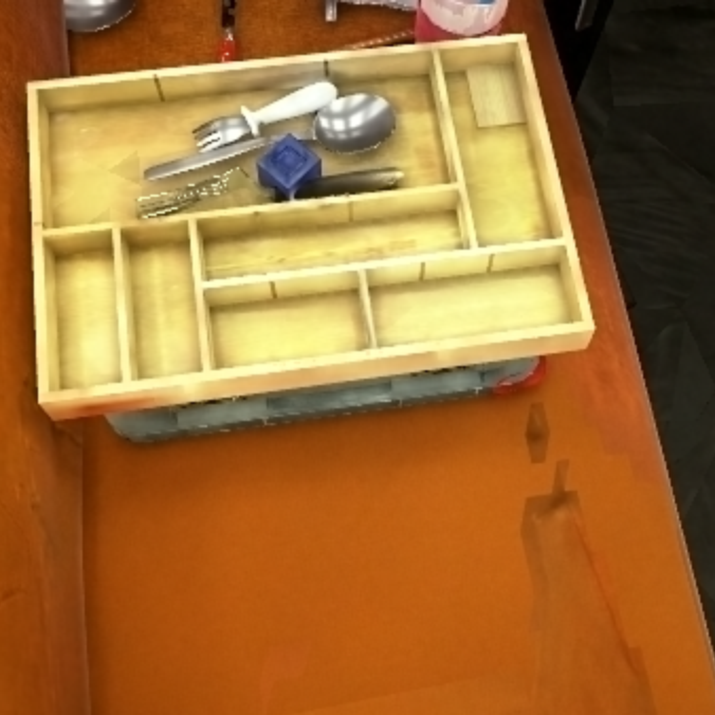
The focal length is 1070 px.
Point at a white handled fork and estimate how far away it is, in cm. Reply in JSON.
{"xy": [299, 102], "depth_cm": 96.6}
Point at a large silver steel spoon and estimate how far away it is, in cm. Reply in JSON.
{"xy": [358, 117], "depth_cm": 97.5}
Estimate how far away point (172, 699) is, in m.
0.910
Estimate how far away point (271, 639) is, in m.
0.930
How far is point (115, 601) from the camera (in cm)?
93.9
